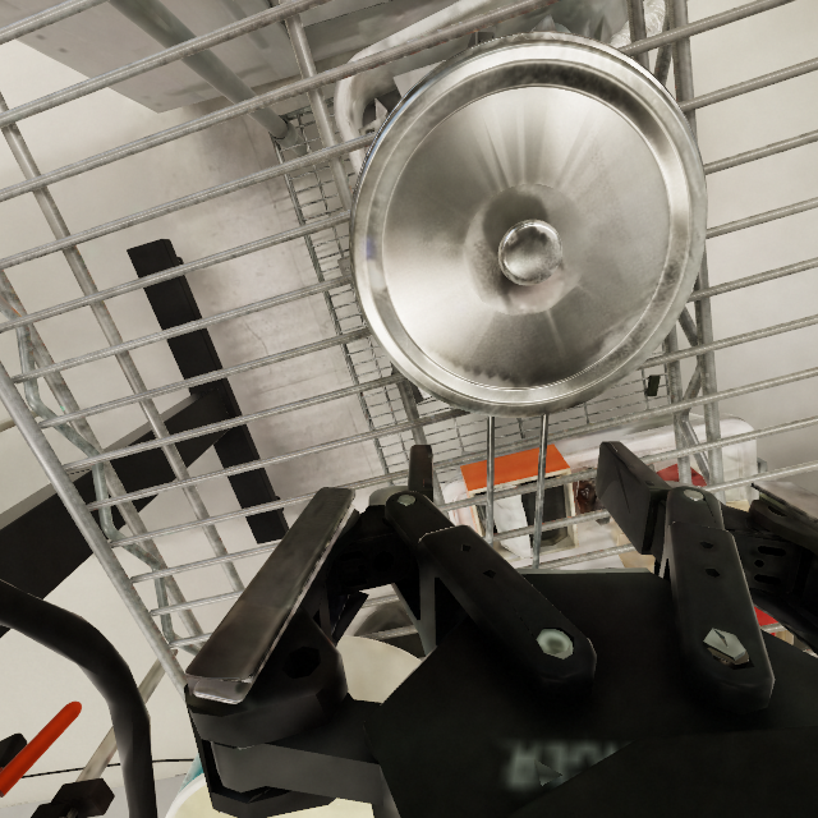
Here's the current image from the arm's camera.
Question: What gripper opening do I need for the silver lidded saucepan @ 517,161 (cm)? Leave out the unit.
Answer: 9.7

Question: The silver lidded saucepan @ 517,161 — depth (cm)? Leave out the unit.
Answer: 11.9

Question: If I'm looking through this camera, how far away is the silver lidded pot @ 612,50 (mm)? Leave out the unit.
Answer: 111

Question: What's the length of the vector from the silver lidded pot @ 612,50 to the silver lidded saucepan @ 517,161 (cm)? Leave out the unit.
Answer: 3.3

